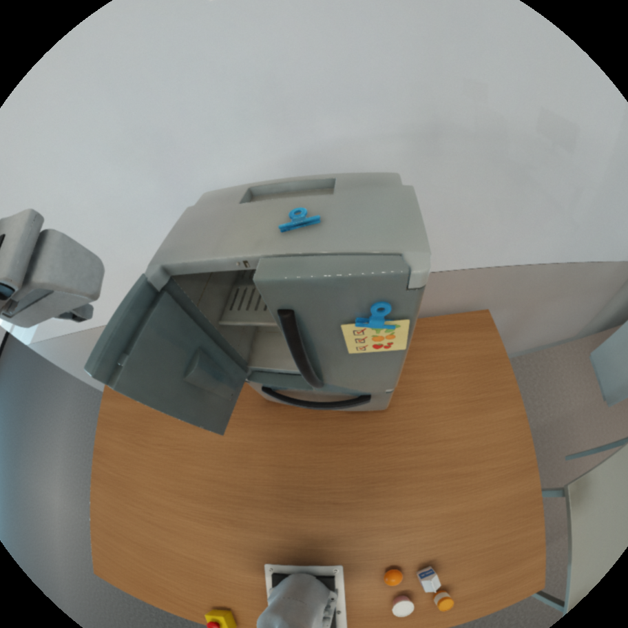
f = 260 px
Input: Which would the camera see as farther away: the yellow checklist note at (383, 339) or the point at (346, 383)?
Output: the point at (346, 383)
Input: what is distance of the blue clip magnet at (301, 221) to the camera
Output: About 30.1 centimeters.
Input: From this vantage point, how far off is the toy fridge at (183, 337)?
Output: Approximately 38.4 centimeters.
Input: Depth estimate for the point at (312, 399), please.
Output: The camera is 64.4 centimeters from the point at (312, 399).
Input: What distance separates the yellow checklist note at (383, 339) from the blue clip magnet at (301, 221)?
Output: Roughly 18.6 centimeters in a straight line.
